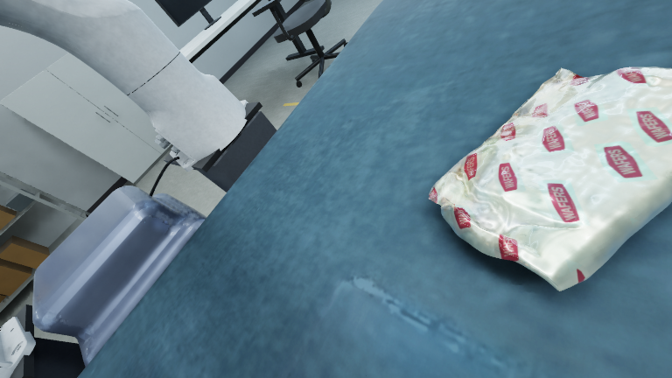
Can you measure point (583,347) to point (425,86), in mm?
262

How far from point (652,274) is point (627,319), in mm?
27

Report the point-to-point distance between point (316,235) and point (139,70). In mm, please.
360

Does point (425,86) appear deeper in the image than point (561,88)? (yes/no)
Yes.

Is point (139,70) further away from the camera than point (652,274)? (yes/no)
Yes.

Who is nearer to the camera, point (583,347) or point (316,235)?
point (583,347)

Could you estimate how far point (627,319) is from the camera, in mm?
118

